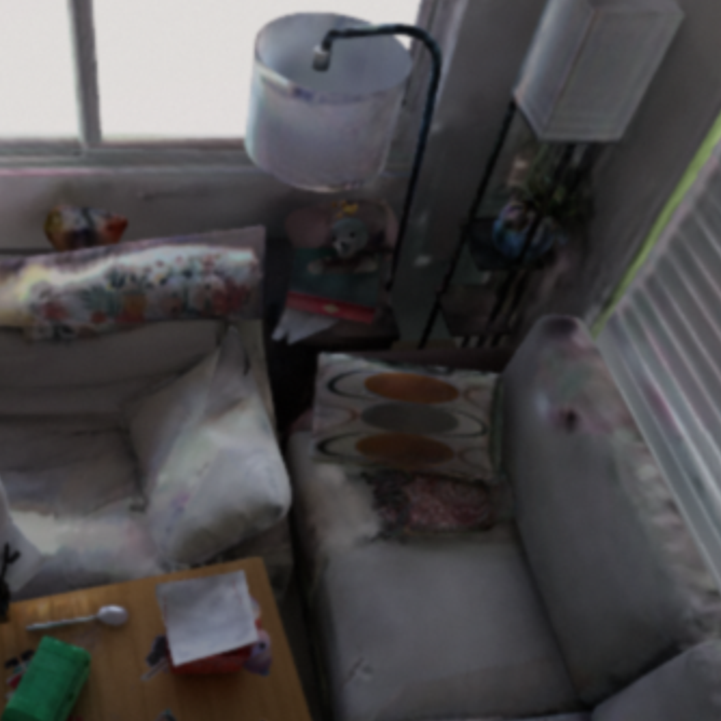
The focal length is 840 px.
Q1. Is the arc lamp at pixel (333,59) nearer than 100 cm to the camera or not? Reply YES or NO.
A1. NO

Q2. What distance separates the patterned cushion at pixel (409,413) from the camera? Tell me briefly.
A2. Looks like 214 cm.

Q3. Distance between the flowered pillow at pixel (186,266) and the patterned cushion at pixel (409,413) please
Answer in a sentence.
A3. My estimate is 68 cm.

Q4. Tell me the distance from the viewpoint to the flowered pillow at pixel (186,266). Tell me briefly.
A4. 214 cm, roughly.

Q5. Tell me the distance between the camera and the shelf lamp at pixel (590,29). Tell me briefly.
A5. Maybe 200 cm.

Q6. camera to the reddish patterned cloth at pixel (463,512) distance pls
Tell me briefly.
A6. 214 cm or so.

